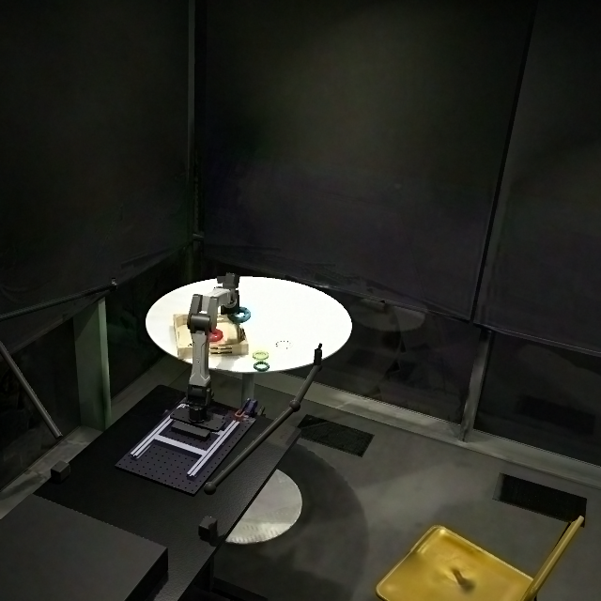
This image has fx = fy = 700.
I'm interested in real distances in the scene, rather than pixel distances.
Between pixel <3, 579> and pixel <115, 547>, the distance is 0.3 metres.
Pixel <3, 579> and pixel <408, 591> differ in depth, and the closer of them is pixel <3, 579>.
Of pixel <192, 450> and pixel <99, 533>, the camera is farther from pixel <192, 450>.
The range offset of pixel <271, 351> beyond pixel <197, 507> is 0.7 metres.
